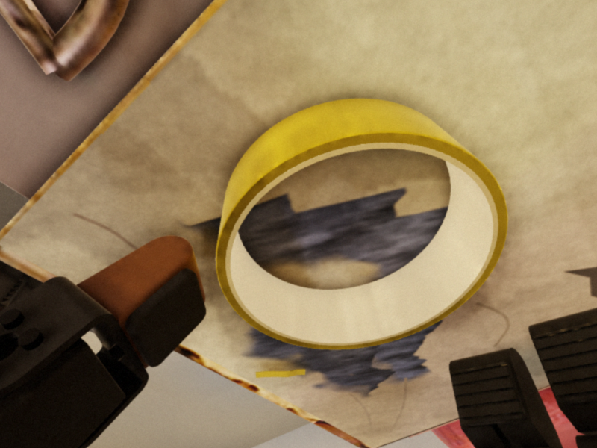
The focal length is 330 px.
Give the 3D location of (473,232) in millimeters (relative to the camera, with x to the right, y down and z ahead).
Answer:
(52, 2, 103)

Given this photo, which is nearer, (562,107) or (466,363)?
(562,107)

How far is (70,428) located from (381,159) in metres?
0.105

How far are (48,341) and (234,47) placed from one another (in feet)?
0.253

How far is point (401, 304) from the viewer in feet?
0.403

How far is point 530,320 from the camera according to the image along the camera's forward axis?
0.162 m

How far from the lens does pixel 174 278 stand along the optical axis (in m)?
0.087

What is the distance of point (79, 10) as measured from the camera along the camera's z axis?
2.85 inches

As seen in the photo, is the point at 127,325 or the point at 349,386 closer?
the point at 127,325

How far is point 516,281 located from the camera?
144mm

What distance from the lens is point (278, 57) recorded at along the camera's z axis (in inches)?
3.20

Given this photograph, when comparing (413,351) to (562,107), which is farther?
(413,351)

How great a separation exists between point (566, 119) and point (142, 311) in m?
0.129

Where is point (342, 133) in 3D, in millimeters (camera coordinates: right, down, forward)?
(9, -20, 72)

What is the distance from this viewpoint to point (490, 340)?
169 millimetres

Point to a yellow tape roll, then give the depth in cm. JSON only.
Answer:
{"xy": [330, 131], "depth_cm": 7.4}

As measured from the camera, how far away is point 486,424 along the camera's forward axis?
0.117 m

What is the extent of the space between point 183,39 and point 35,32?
0.035 metres

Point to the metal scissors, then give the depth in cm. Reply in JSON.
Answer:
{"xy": [57, 48], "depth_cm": 7.6}
